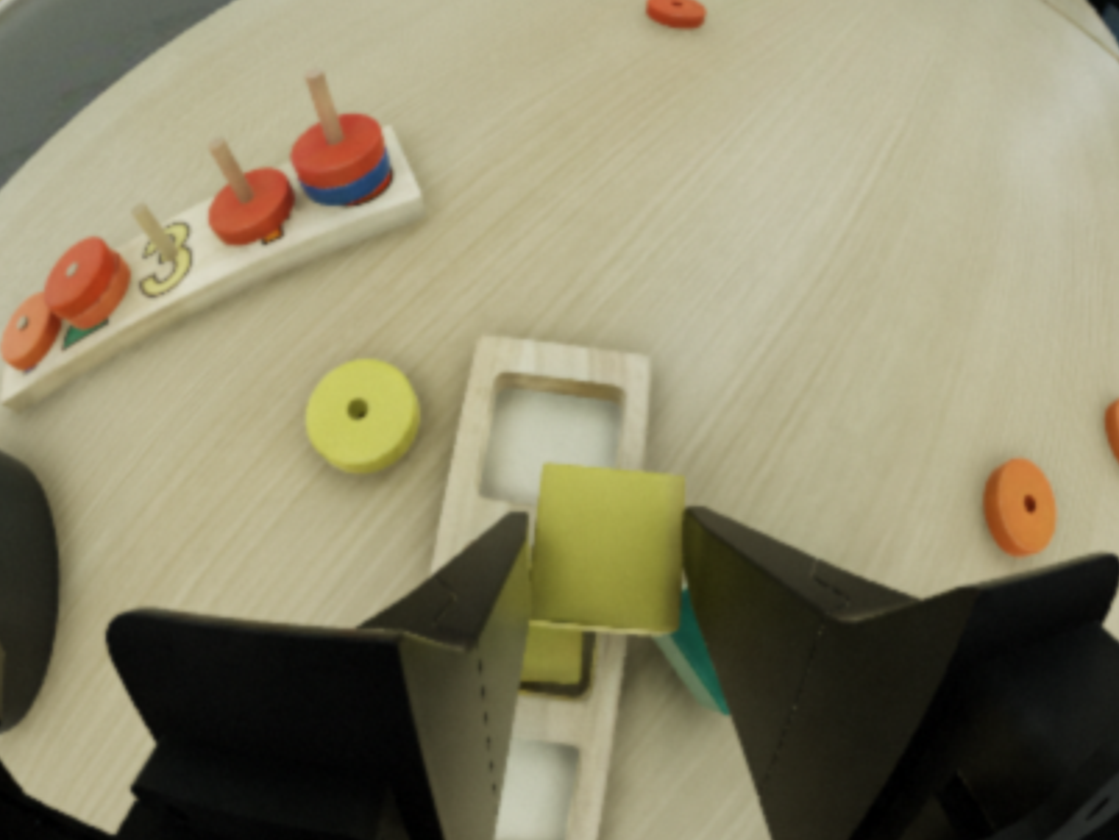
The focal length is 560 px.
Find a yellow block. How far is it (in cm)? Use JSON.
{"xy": [608, 579], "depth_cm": 10.2}
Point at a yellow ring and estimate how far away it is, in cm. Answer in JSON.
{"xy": [363, 454], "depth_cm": 16.0}
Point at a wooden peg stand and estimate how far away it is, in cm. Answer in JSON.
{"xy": [187, 271], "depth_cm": 18.8}
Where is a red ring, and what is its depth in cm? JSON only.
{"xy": [366, 132], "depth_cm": 18.4}
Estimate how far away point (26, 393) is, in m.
0.18
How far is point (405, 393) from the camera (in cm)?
16.7
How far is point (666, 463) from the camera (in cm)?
16.8
